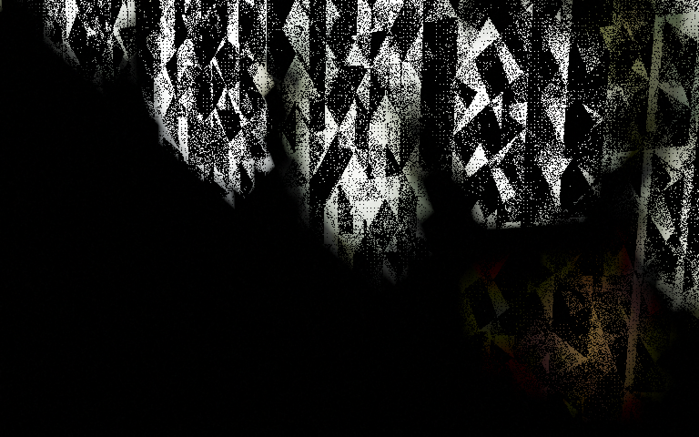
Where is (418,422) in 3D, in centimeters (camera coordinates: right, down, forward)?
(5.0, 14.8, 123.8)

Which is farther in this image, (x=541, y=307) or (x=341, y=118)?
(x=341, y=118)

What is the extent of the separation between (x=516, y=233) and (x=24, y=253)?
448 mm

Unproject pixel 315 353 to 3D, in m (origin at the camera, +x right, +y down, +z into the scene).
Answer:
(-0.026, 0.103, 1.299)

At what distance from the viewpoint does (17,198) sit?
1534 mm

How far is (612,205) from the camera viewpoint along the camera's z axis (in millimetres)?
1062

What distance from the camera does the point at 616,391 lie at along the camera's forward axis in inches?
43.23

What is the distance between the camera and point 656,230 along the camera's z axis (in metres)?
1.043

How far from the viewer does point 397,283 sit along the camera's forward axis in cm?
121.6

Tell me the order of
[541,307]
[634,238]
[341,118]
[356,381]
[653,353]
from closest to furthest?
1. [634,238]
2. [541,307]
3. [341,118]
4. [653,353]
5. [356,381]

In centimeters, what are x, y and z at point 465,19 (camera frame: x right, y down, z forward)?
(7.5, -12.9, 110.7)

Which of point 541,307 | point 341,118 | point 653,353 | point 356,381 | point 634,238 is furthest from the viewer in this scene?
point 356,381

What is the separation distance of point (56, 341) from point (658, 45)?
1.999 feet

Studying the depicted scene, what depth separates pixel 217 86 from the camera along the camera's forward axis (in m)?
1.299

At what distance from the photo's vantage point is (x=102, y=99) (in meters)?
1.406

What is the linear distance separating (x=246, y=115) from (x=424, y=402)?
25.4 centimetres

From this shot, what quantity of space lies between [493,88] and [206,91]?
11.37 inches

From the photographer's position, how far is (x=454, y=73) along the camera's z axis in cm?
112.6

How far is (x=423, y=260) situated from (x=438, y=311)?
1.185 ft

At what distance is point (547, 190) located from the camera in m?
1.096

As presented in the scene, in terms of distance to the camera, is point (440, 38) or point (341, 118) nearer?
point (440, 38)

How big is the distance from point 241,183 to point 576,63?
34.6cm

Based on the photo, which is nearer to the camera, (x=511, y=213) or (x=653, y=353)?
(x=511, y=213)
